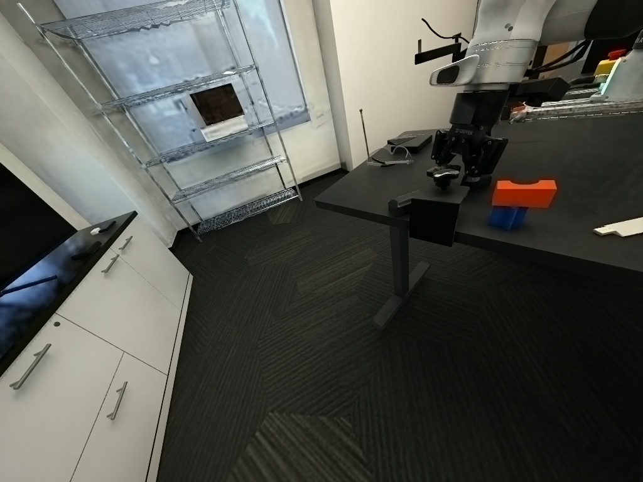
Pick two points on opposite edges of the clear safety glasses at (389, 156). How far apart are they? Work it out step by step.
Actual size ~ 14.3 cm
Opposite edges: (367, 159), (410, 154)
Apparent size = sqrt((410 - 367)**2 + (159 - 154)**2) = 43 px
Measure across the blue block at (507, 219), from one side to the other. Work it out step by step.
Actual size ~ 4.1 cm
Opposite edges: (507, 230), (508, 205)
Apparent size = sqrt((508 - 507)**2 + (230 - 205)**2) = 25 px
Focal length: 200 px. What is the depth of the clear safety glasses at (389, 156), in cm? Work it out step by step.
Distance = focal length * actual size / apparent size = 200 * 14.3 / 43 = 66.5 cm
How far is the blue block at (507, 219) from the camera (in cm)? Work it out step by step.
Distance = focal length * actual size / apparent size = 200 * 4.1 / 25 = 32.8 cm
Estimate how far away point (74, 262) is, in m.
0.968
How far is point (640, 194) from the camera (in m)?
0.314
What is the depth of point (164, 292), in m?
1.362
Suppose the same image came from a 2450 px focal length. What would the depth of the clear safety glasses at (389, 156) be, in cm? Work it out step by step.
Distance = focal length * actual size / apparent size = 2450 * 14.3 / 43 = 814.8 cm
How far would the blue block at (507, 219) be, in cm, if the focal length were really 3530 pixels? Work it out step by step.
Distance = focal length * actual size / apparent size = 3530 * 4.1 / 25 = 578.9 cm
